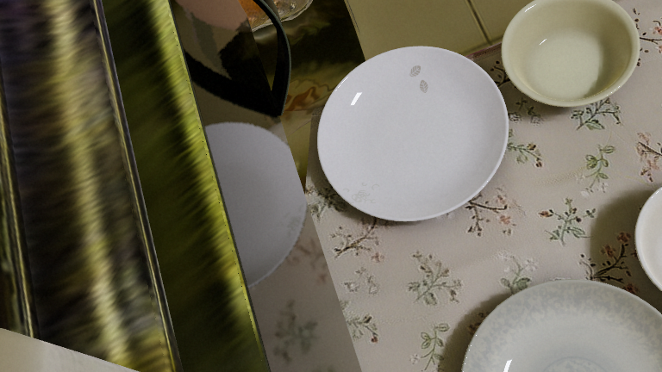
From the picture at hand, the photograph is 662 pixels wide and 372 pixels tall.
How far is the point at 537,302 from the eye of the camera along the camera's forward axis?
1.993 feet

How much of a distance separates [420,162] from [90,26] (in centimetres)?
37.6

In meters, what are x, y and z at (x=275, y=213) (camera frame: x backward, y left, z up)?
(-0.446, 0.032, -0.015)

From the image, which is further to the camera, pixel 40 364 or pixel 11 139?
pixel 11 139

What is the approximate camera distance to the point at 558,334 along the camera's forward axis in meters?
0.609

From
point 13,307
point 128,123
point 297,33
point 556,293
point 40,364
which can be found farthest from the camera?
point 297,33

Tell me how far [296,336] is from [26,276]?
12.6cm

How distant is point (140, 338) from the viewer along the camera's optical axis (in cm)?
30.9

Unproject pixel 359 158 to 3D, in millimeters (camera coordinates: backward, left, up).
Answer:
(-706, -26, 24)

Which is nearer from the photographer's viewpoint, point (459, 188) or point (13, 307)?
point (13, 307)

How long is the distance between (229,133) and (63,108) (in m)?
0.085

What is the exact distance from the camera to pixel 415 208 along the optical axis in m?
0.667

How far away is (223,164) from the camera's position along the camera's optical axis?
0.368m

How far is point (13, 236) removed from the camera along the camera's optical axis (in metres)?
0.330

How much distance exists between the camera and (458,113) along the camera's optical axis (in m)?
0.700

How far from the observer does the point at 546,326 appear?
0.611 m

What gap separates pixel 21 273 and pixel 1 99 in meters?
0.091
